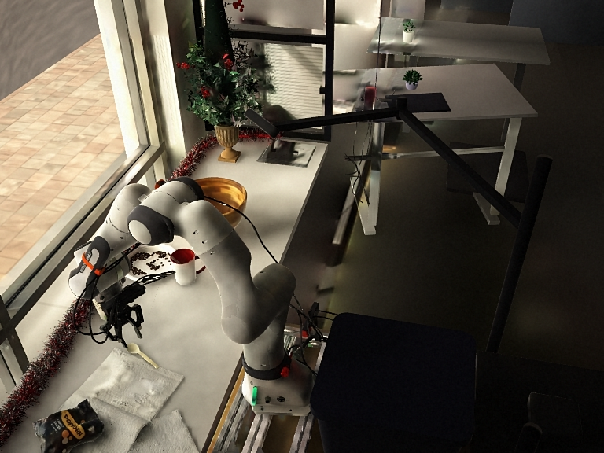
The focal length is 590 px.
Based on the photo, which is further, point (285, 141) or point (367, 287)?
point (367, 287)

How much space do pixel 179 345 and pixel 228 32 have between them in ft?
4.415

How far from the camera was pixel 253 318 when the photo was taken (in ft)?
4.603

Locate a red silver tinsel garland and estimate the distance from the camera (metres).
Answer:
(20, 399), 1.725 metres

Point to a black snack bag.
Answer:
(56, 429)

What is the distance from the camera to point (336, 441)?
1.495 meters

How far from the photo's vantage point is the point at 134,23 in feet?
8.303

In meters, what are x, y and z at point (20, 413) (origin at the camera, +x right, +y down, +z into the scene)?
(-0.812, 0.540, 1.714)

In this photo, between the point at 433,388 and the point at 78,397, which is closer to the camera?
the point at 433,388

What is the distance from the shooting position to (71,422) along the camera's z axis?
1660 millimetres

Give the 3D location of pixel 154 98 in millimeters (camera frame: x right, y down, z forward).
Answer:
(-688, -596, 2768)

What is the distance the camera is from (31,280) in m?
2.115

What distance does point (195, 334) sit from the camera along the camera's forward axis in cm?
197.9

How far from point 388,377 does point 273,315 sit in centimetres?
33.6

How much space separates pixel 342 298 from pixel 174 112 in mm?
1397

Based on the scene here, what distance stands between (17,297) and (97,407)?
56.7 centimetres

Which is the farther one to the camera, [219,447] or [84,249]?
[84,249]

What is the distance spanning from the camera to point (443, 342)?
5.220ft

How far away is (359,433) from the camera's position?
56.98 inches
